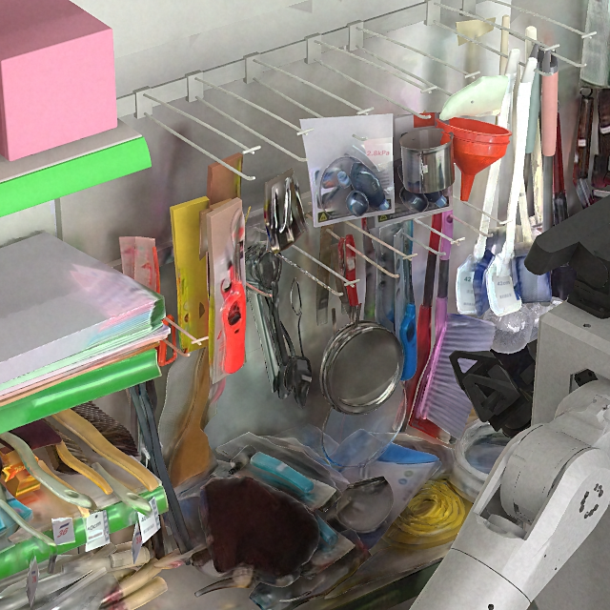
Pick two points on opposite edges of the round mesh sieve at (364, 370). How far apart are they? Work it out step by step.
True span ≈ 15.7 cm
Opposite edges: (333, 403), (397, 338)
Apparent span = √((397 - 333)² + (403 - 338)²) = 91 px
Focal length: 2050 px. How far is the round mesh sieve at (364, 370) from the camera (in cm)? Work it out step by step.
Distance = focal length · true span / apparent span = 2050 · 15.7 / 91 = 353.7 cm
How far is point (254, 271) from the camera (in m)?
3.362
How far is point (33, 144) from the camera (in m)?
2.787
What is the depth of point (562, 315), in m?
2.549
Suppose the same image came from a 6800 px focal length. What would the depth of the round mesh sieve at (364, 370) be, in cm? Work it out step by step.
Distance = focal length · true span / apparent span = 6800 · 15.7 / 91 = 1173.2 cm
